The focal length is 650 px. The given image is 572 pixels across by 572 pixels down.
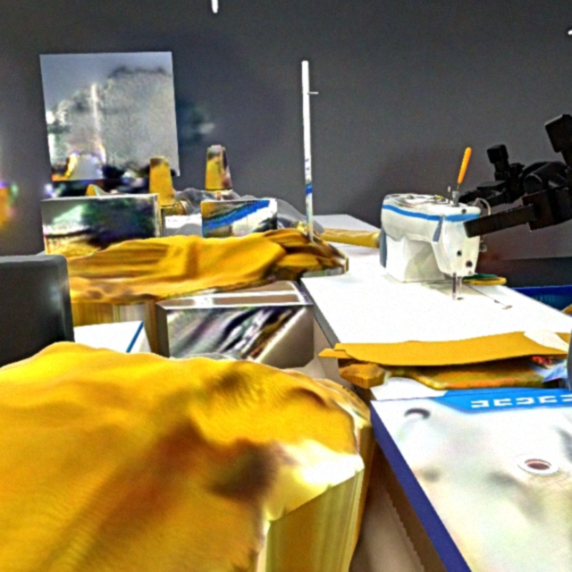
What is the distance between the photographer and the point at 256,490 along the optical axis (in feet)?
2.059

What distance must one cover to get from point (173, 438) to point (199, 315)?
2.942 feet

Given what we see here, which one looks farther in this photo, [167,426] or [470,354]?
[470,354]

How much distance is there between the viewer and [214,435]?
2.287 ft

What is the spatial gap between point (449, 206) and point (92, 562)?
1188 mm

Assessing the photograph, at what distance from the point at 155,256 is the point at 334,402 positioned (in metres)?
1.129

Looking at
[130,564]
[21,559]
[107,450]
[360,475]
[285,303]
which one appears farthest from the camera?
[285,303]

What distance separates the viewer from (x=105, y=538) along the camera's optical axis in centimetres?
49.8

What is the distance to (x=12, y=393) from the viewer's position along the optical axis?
64.6cm

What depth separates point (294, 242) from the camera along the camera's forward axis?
193.8 centimetres

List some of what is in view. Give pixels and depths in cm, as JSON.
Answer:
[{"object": "yellow thread cone", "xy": [217, 159], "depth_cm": 239.1}, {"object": "white sewing machine", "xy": [420, 243], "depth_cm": 171.6}, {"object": "thread stand", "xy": [307, 142], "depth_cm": 193.7}]

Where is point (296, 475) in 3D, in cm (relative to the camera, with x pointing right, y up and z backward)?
(1.0, -18.9, -64.5)

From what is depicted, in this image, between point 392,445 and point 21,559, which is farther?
point 392,445

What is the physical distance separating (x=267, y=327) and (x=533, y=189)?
89.0 centimetres

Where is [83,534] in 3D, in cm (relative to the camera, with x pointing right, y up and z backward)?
(-15.4, -18.9, -49.0)

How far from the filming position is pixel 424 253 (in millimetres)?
1737

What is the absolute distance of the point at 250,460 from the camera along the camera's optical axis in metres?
0.665

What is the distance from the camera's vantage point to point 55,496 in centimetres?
51.3
